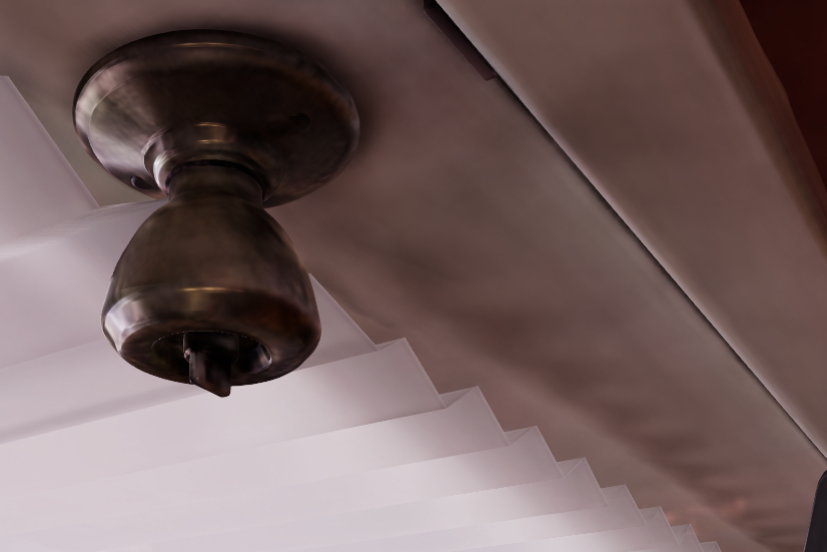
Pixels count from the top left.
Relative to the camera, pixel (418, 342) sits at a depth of 38.2 centimeters.
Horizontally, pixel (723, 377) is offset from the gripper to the right.
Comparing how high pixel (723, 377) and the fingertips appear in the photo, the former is higher.
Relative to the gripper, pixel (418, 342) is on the right.
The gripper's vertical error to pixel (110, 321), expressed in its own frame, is 2.2 centimeters down.
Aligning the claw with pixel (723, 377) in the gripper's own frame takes 14.8 centimeters to the right and 10.9 centimeters down.
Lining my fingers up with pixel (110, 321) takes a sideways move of 5.0 centimeters to the left.
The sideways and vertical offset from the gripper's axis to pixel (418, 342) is 2.8 centimeters to the right and 8.2 centimeters down.
